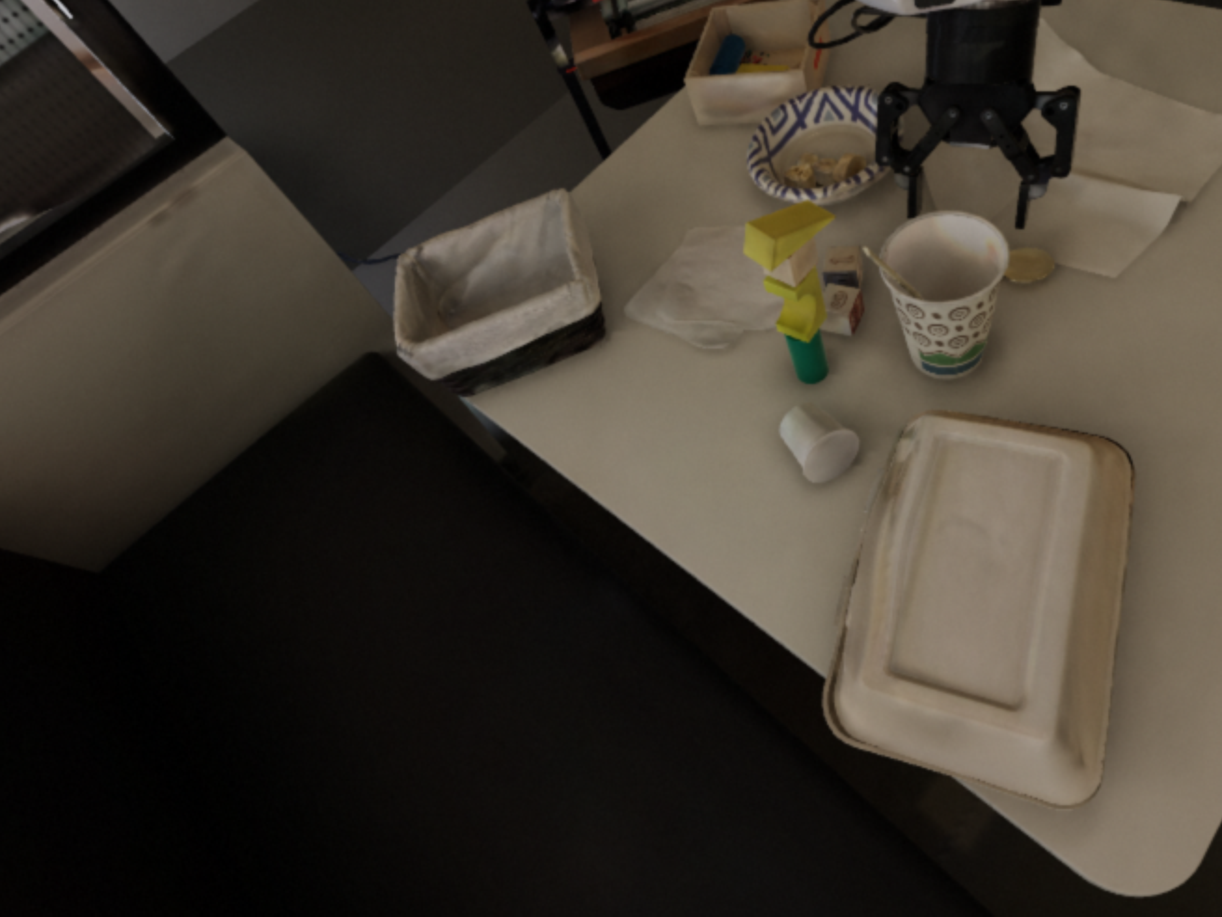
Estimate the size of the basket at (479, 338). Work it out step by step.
Actual span ≈ 18.6 cm
Edge pixels: (394, 339), (594, 261)
Span in the image = √((594 - 394)² + (339 - 261)²) = 215 px
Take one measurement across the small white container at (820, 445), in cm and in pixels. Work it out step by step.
Actual span ≈ 6.1 cm
Edge pixels: (788, 412), (844, 469)
Span in the image = √((844 - 788)² + (469 - 412)²) = 80 px
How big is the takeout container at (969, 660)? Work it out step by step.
Actual span ≈ 21.6 cm
Edge pixels: (957, 777), (1008, 419)
Span in the image = √((1008 - 957)² + (777 - 419)²) = 362 px
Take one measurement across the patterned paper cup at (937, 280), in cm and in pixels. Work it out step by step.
Actual span ≈ 12.7 cm
Edge pixels: (914, 364), (957, 210)
Span in the image = √((957 - 914)² + (364 - 210)²) = 160 px
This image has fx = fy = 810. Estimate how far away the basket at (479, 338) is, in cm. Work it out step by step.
Distance from the camera = focal length × actual span / span in the image = 810 × 18.6 / 215 = 70.1 cm
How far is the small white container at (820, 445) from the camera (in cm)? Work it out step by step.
Distance from the camera = focal length × actual span / span in the image = 810 × 6.1 / 80 = 61.8 cm
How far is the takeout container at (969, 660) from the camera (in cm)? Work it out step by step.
Distance from the camera = focal length × actual span / span in the image = 810 × 21.6 / 362 = 48.3 cm
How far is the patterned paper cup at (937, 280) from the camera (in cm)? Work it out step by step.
Distance from the camera = focal length × actual span / span in the image = 810 × 12.7 / 160 = 64.3 cm
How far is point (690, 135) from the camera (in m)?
0.912
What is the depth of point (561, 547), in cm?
94.9
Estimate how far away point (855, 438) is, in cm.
60.8
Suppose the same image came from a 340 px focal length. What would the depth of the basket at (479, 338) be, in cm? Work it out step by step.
Distance from the camera = focal length × actual span / span in the image = 340 × 18.6 / 215 = 29.4 cm
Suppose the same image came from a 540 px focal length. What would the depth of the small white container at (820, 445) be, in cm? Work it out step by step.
Distance from the camera = focal length × actual span / span in the image = 540 × 6.1 / 80 = 41.2 cm
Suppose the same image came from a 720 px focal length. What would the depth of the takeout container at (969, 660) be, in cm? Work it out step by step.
Distance from the camera = focal length × actual span / span in the image = 720 × 21.6 / 362 = 43.0 cm
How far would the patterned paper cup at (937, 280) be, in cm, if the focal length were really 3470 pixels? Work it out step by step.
Distance from the camera = focal length × actual span / span in the image = 3470 × 12.7 / 160 = 275.4 cm
